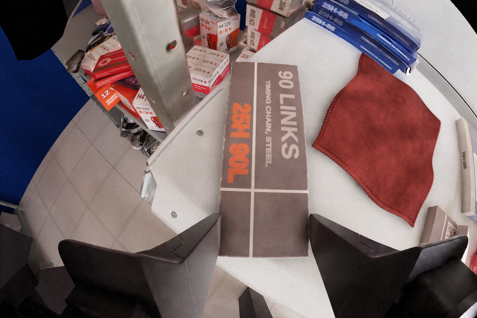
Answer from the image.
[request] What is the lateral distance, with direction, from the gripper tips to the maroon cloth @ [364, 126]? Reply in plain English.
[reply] 89 mm to the right, approximately.
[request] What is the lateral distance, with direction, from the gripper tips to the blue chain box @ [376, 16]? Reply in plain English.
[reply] 124 mm to the right, approximately.
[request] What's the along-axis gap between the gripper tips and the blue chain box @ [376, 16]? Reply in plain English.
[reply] That'd be 83 mm.
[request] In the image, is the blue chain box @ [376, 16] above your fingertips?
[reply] Yes.
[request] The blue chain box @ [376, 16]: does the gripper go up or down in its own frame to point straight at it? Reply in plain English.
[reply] Move the gripper up.
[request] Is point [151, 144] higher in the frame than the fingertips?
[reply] Yes.
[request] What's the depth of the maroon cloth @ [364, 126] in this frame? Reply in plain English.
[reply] Depth: 152 mm.
